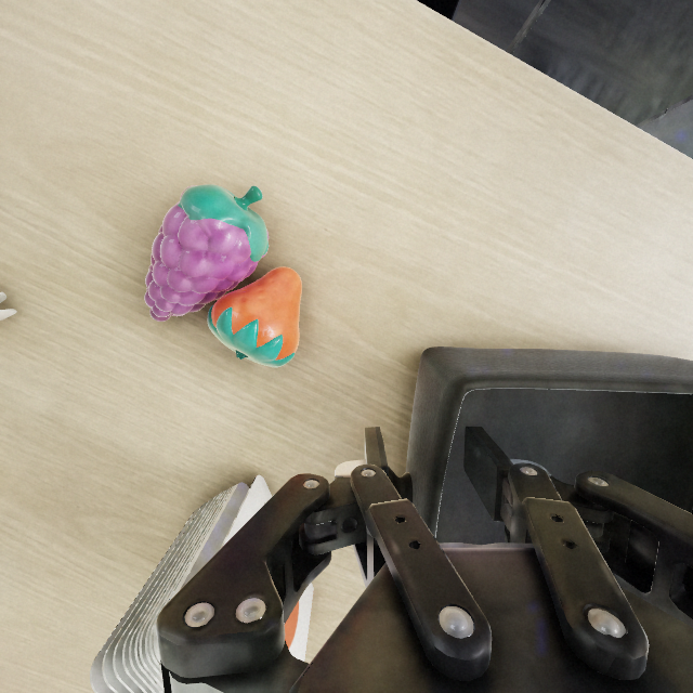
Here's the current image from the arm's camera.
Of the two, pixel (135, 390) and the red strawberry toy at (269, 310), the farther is pixel (135, 390).
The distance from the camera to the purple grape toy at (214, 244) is 15.1 cm.
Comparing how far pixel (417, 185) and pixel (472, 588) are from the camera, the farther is pixel (417, 185).
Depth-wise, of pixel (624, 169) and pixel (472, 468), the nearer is pixel (472, 468).
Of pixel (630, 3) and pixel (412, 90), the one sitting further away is pixel (630, 3).
